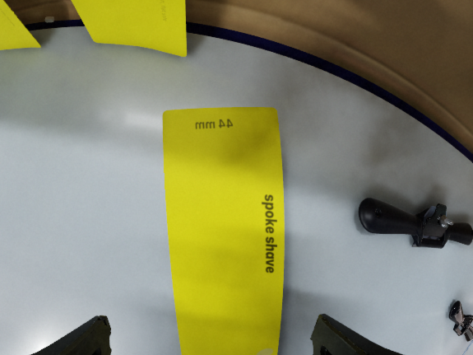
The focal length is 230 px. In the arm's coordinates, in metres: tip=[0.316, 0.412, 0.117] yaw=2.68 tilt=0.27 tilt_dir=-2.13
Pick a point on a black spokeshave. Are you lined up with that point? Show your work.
Black spokeshave: at (438, 227)
Going straight down, the gripper lands at: (207, 275)
Gap right in the picture ≈ 0.212 m
Gap up in the picture ≈ 0.022 m
Picture right, in the arm's axes = (cos(yaw), sin(yaw)) = (cos(2.68), sin(2.68)) = (-0.895, 0.445)
Picture up, in the arm's axes = (-sin(yaw), cos(yaw)) = (-0.445, -0.895)
Move = gap right × picture right + gap up × picture up = 0.212 × (-0.895, 0.445) + 0.022 × (-0.445, -0.895) = (-0.200, 0.075) m
New position = tip + move = (0.316, 0.412) + (-0.200, 0.075) = (0.116, 0.487) m
Length of the move = √((-0.200)² + 0.075²) = 0.214 m
Lined up (within 0.02 m)? 0.214 ≥ 0.02, so no
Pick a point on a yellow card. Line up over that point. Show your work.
Yellow card: at (220, 167)
Going straight down, the gripper lands at: (207, 275)
Gap right in the picture ≈ 0.008 m
Gap up in the picture ≈ 0.071 m
Picture right, in the arm's axes = (cos(yaw), sin(yaw)) = (cos(2.68), sin(2.68)) = (-0.895, 0.445)
Picture up, in the arm's axes = (-sin(yaw), cos(yaw)) = (-0.445, -0.895)
Move = gap right × picture right + gap up × picture up = 0.008 × (-0.895, 0.445) + 0.071 × (-0.445, -0.895) = (-0.039, -0.060) m
New position = tip + move = (0.316, 0.412) + (-0.039, -0.060) = (0.277, 0.352) m
Length of the move = √((-0.039)² + (-0.060)²) = 0.072 m
Already lined up (within 0.02 m)? 0.072 ≥ 0.02, so no
